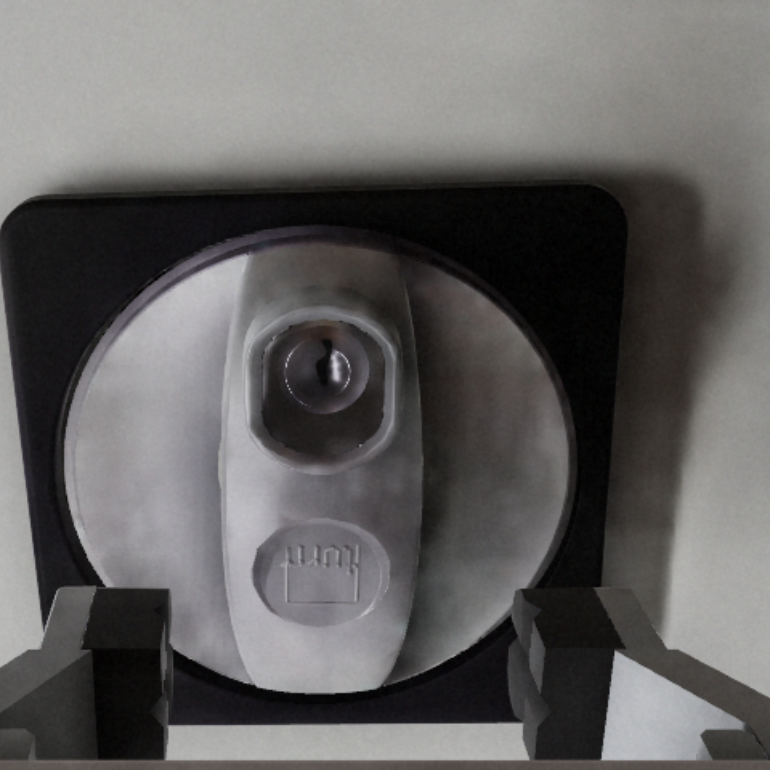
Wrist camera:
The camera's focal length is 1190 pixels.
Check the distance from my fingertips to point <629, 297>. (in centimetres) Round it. 6
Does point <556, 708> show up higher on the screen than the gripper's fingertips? no
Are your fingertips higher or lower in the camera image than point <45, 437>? lower
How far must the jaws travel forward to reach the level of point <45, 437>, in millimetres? 22
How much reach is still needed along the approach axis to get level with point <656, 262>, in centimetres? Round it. 2
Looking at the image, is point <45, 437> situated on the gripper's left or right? left
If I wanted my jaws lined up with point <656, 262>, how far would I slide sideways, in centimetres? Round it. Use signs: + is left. -4
